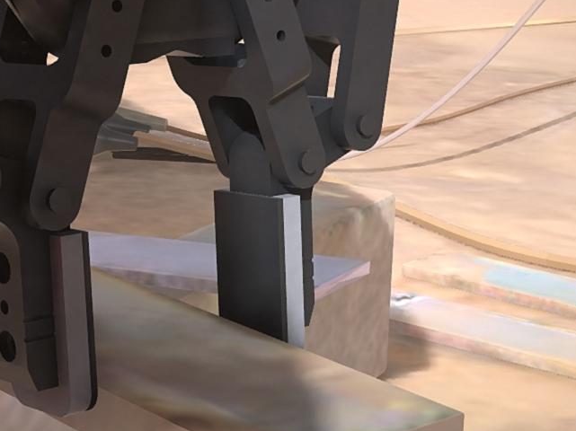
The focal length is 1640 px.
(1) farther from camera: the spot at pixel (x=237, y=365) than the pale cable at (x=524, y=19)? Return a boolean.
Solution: False
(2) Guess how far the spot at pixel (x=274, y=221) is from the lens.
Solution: Around 359 mm
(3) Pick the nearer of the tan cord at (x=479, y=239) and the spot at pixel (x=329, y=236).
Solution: The spot at pixel (x=329, y=236)
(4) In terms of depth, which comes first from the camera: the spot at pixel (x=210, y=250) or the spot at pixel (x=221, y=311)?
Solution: The spot at pixel (x=221, y=311)
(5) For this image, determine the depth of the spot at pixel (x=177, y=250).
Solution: Around 651 mm
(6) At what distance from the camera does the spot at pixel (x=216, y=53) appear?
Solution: Around 343 mm
